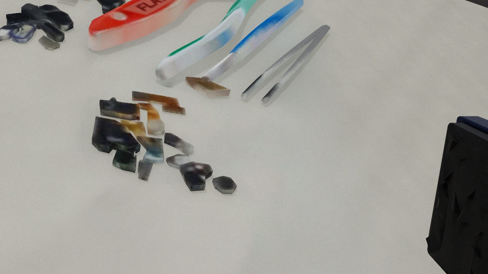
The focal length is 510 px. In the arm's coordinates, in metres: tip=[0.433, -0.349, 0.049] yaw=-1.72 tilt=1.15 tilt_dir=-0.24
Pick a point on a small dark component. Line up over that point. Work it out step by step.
Small dark component: pixel (122, 161)
Spot straight below the gripper: below the picture
Error right in the picture ≈ -0.014 m
Error up in the picture ≈ 0.100 m
Picture right, in the arm's axes = (cos(yaw), sin(yaw)) = (cos(-1.72), sin(-1.72)) = (-0.149, -0.989)
Picture up, in the arm's axes = (-sin(yaw), cos(yaw)) = (0.989, -0.149)
Move = error right × picture right + error up × picture up = -0.014 × (-0.149, -0.989) + 0.100 × (0.989, -0.149) = (0.101, -0.001) m
New position = tip + move = (0.433, -0.349) + (0.101, -0.001) = (0.534, -0.350) m
Length of the move = √(0.101² + (-0.001)²) = 0.101 m
Lined up before moving (within 0.02 m)? 0.101 ≥ 0.02, so no
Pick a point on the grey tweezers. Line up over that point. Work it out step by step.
Grey tweezers: pixel (261, 79)
Spot straight below the gripper: below the picture
Error right in the picture ≈ 0.057 m
Error up in the picture ≈ 0.182 m
Picture right, in the arm's axes = (cos(yaw), sin(yaw)) = (cos(-1.72), sin(-1.72)) = (-0.149, -0.989)
Picture up, in the arm's axes = (-sin(yaw), cos(yaw)) = (0.989, -0.149)
Move = error right × picture right + error up × picture up = 0.057 × (-0.149, -0.989) + 0.182 × (0.989, -0.149) = (0.172, -0.083) m
New position = tip + move = (0.433, -0.349) + (0.172, -0.083) = (0.605, -0.432) m
Length of the move = √(0.172² + (-0.083)²) = 0.191 m
Lined up before moving (within 0.02 m)? 0.191 ≥ 0.02, so no
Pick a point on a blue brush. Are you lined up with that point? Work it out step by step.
Blue brush: pixel (241, 52)
Spot straight below the gripper: below the picture
Error right in the picture ≈ 0.046 m
Error up in the picture ≈ 0.203 m
Picture right, in the arm's axes = (cos(yaw), sin(yaw)) = (cos(-1.72), sin(-1.72)) = (-0.149, -0.989)
Picture up, in the arm's axes = (-sin(yaw), cos(yaw)) = (0.989, -0.149)
Move = error right × picture right + error up × picture up = 0.046 × (-0.149, -0.989) + 0.203 × (0.989, -0.149) = (0.194, -0.076) m
New position = tip + move = (0.433, -0.349) + (0.194, -0.076) = (0.627, -0.425) m
Length of the move = √(0.194² + (-0.076)²) = 0.208 m
Lined up (within 0.02 m)? 0.208 ≥ 0.02, so no
